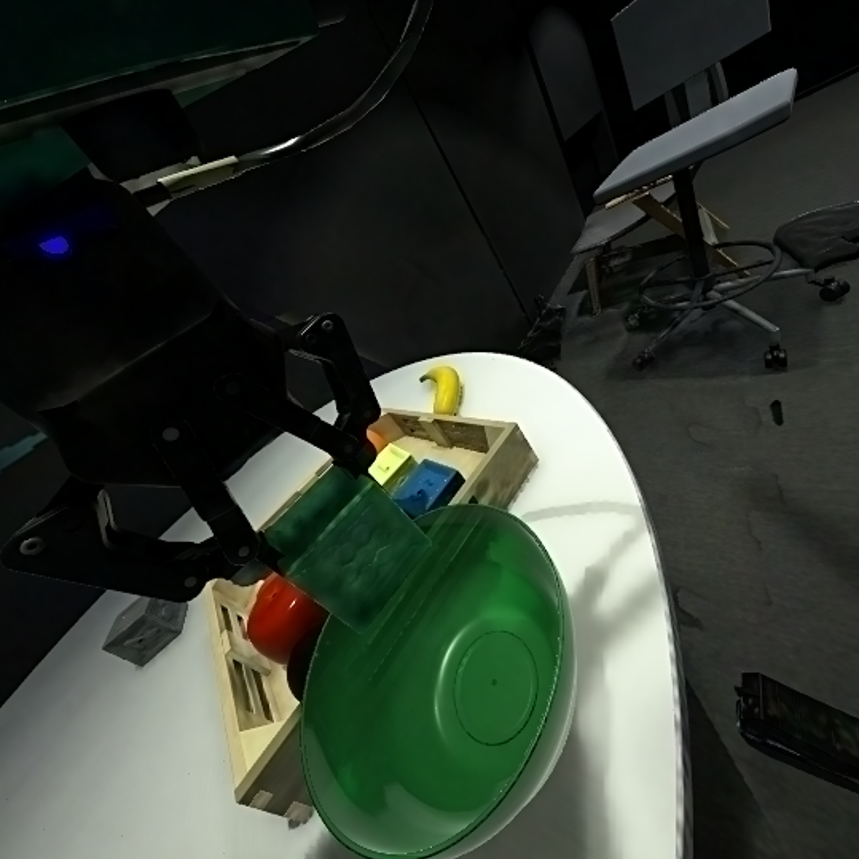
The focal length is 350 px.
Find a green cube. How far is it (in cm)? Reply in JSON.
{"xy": [367, 558], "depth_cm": 17.2}
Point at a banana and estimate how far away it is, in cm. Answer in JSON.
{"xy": [450, 381], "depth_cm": 53.1}
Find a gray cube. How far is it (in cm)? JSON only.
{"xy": [131, 644], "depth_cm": 42.6}
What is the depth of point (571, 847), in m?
0.158
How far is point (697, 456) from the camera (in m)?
1.078
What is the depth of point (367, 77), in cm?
149.4
